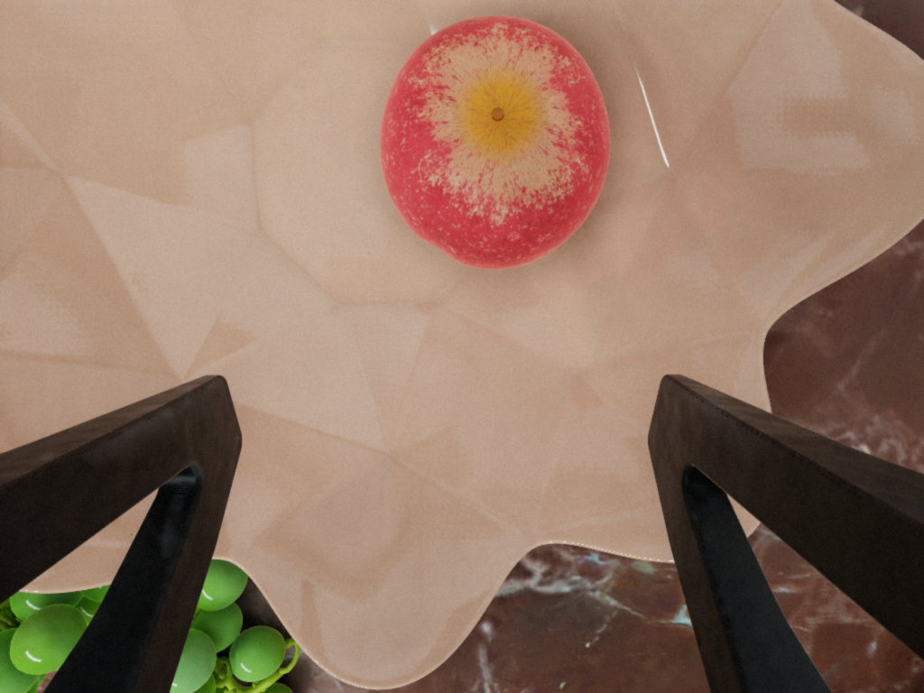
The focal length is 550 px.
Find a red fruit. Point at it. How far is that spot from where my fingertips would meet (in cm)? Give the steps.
Where the fingertips would meet: pixel (444, 408), depth ≈ 9.0 cm
Red fruit: pixel (537, 125), depth ≈ 11.7 cm
Forward = object depth − fingertip depth = 11.7 − 9.0 = 2.7 cm
Right of the fingertips ≈ 1.9 cm
Down from the fingertips ≈ -5.7 cm
Straight-line distance = √(forward² + right² + down²) = √(2.7² + 1.9² + (-5.7)²) = 6.6 cm
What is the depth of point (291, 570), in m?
0.148
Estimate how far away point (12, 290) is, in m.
0.139
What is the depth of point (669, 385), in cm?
8.3
